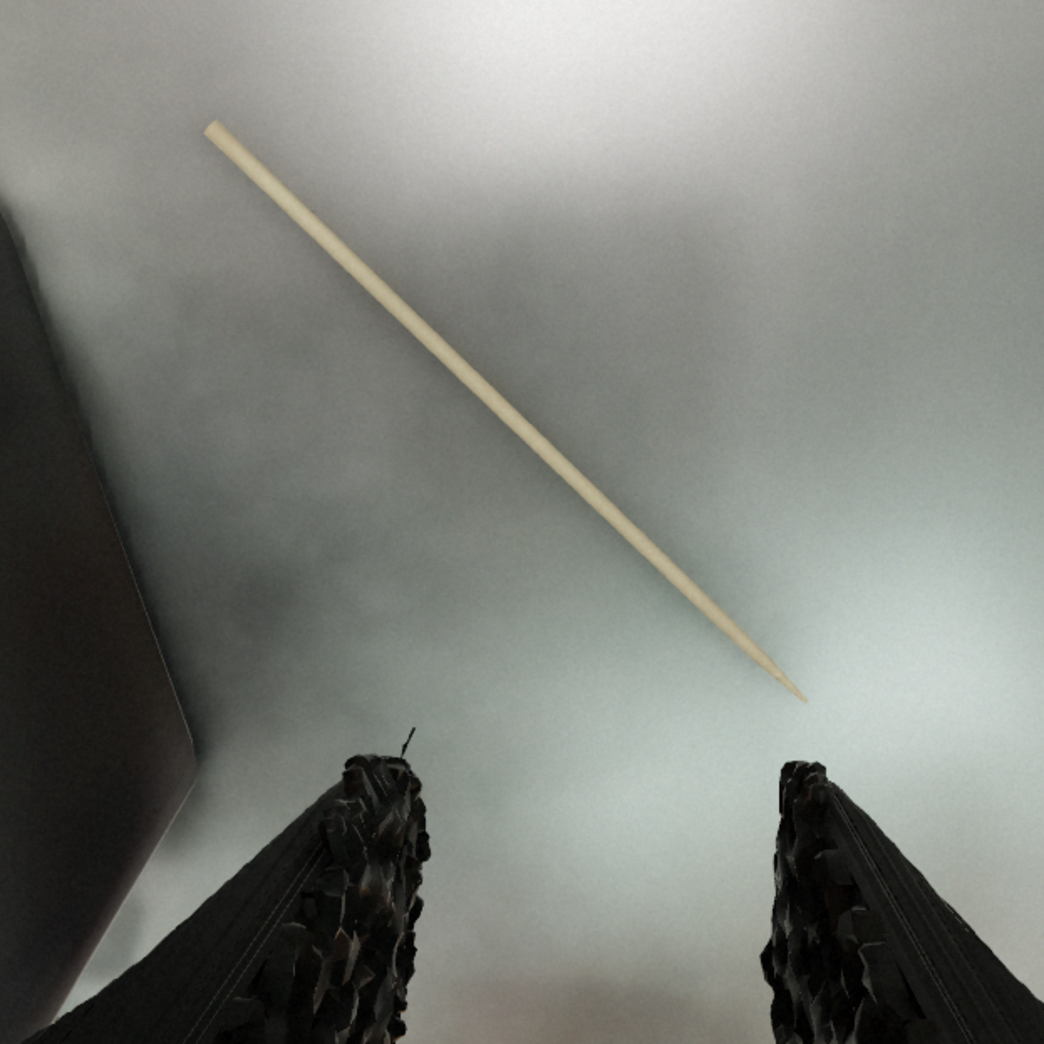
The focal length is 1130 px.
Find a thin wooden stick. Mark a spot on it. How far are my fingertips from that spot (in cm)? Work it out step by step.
Where the fingertips would meet: pixel (595, 820), depth ≈ 9.7 cm
Thin wooden stick: pixel (505, 409), depth ≈ 20.1 cm
Forward = object depth − fingertip depth = 20.1 − 9.7 = 10.4 cm
Right of the fingertips ≈ -2.1 cm
Down from the fingertips ≈ -4.8 cm
Straight-line distance = √(forward² + right² + down²) = √(10.4² + (-2.1)² + (-4.8)²) = 11.6 cm
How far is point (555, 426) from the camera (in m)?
0.206
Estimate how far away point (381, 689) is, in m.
0.223
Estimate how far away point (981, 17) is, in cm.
18.6
